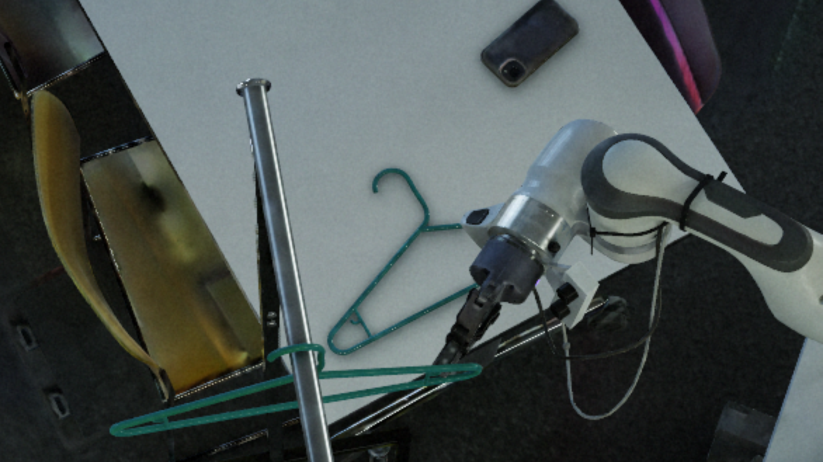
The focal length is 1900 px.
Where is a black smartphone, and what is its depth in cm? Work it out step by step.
Pixel: (540, 24)
Edges: (493, 74), (565, 10)
Size in the image = sqrt((565 - 493)^2 + (74 - 10)^2) = 96 px
Actual size: about 15.8 cm
Distance from the camera = focal length * actual size / size in the image = 1900 * 15.8 / 96 = 312.7 cm
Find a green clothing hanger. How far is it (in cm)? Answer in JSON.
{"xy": [339, 353], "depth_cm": 282.3}
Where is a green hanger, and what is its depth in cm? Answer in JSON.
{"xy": [434, 371], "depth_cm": 209.1}
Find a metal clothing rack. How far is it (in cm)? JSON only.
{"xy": [323, 447], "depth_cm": 190.2}
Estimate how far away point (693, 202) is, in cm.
205.2
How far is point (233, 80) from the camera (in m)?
2.954
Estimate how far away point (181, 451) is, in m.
3.547
